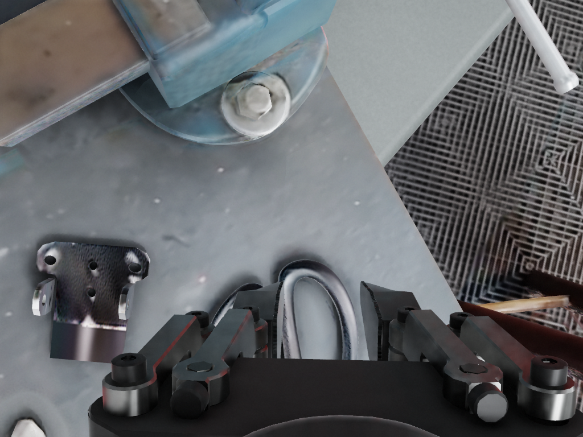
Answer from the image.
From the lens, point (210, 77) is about 289 mm away.
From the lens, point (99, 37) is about 258 mm away.
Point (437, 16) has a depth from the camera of 1010 mm.
